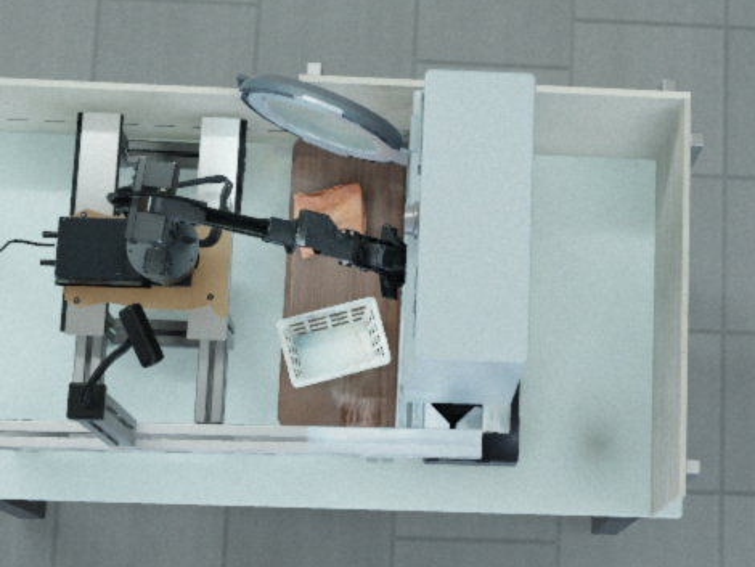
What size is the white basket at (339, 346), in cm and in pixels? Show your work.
Real span ~ 14.6 cm
Opposite edges: (284, 355), (383, 329)
Apparent span = sqrt((383 - 284)**2 + (355 - 329)**2) = 102 px
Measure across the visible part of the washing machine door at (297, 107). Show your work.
Real span ~ 25.1 cm
Opposite edges: (238, 84), (407, 152)
Apparent span = sqrt((407 - 238)**2 + (152 - 84)**2) = 182 px
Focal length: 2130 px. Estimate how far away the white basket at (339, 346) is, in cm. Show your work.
Depth = focal length * real span / apparent span = 2130 * 14.6 / 102 = 304.9 cm
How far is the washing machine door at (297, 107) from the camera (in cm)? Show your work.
Depth = focal length * real span / apparent span = 2130 * 25.1 / 182 = 293.8 cm
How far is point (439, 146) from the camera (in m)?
2.71
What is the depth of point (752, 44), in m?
4.21
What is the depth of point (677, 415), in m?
2.90
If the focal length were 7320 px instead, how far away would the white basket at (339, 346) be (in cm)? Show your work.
Depth = focal length * real span / apparent span = 7320 * 14.6 / 102 = 1047.8 cm
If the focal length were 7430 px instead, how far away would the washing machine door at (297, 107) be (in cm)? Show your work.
Depth = focal length * real span / apparent span = 7430 * 25.1 / 182 = 1024.7 cm
